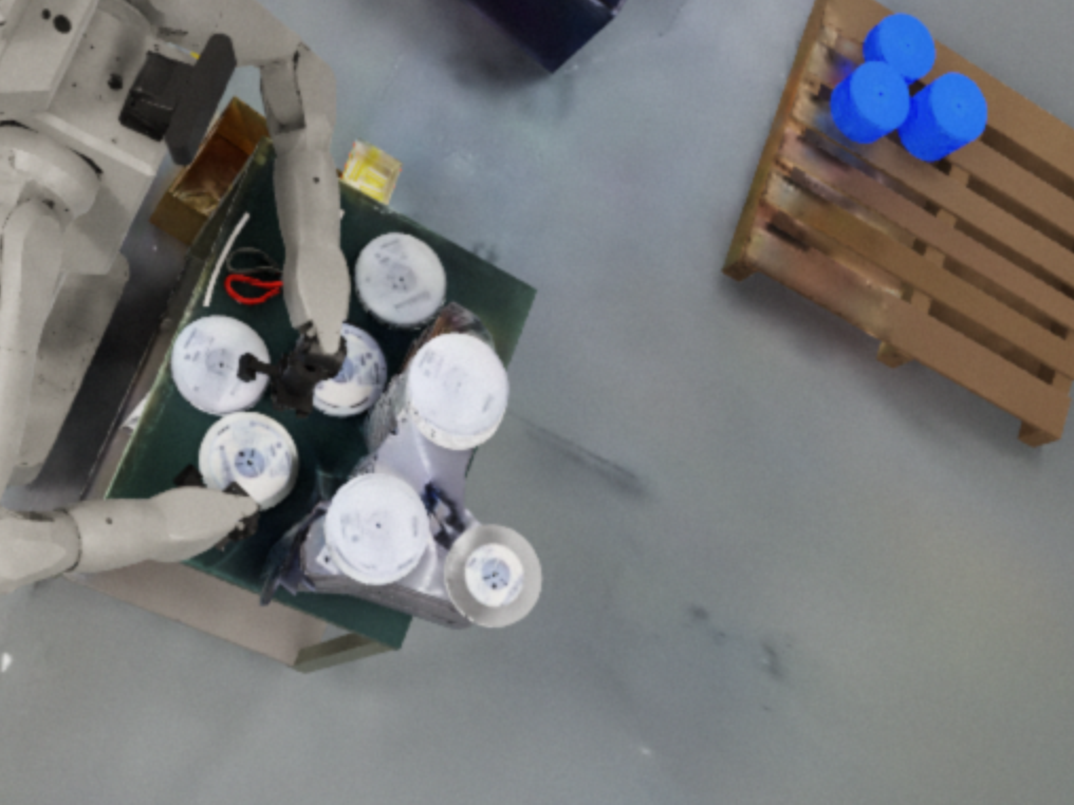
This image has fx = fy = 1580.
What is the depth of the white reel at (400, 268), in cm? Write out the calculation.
Physical size ≈ 17.7 cm
Edge pixels: (400, 234), (400, 326)
Size in the image = 326 − 234 = 92 px
Distance = focal length × physical size ÷ size in the image = 1580 × 17.7 ÷ 92 = 304.0 cm
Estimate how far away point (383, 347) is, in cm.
292.1
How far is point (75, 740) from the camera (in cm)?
331.6
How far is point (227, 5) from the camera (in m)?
2.342
